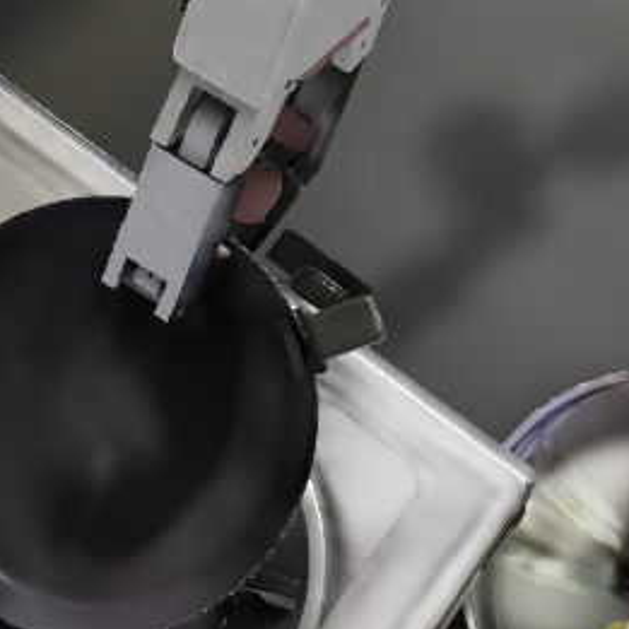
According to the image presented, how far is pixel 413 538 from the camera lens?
2.536ft

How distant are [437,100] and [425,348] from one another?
17.6 centimetres

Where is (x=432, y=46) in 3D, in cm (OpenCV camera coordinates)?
(8.0, -18.2, 104.0)

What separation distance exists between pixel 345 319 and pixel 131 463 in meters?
0.121

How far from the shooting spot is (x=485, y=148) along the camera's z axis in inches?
39.91

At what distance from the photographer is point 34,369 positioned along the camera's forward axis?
2.387 ft

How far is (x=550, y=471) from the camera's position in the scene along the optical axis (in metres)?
0.934

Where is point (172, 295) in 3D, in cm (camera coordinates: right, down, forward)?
(-5.9, -0.8, 64.2)

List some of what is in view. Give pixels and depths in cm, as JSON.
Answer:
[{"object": "black pan", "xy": [27, 403], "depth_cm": 72.6}]

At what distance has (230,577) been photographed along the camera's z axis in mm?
701

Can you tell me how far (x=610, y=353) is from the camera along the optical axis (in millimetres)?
966

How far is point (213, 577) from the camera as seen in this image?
709mm

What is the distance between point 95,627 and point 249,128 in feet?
0.815

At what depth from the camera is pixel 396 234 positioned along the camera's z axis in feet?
3.240
